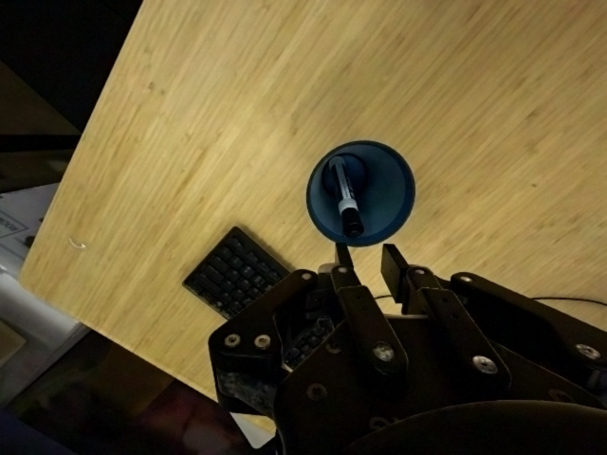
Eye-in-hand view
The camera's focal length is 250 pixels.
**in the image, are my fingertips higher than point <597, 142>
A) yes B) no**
B

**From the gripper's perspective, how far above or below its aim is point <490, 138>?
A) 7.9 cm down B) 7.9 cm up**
B

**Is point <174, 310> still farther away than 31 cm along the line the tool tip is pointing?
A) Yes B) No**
B

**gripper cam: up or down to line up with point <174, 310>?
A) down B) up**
A

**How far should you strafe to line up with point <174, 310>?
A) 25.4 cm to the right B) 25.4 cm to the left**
B

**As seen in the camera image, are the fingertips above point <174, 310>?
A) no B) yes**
B

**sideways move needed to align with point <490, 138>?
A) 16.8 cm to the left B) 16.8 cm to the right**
B

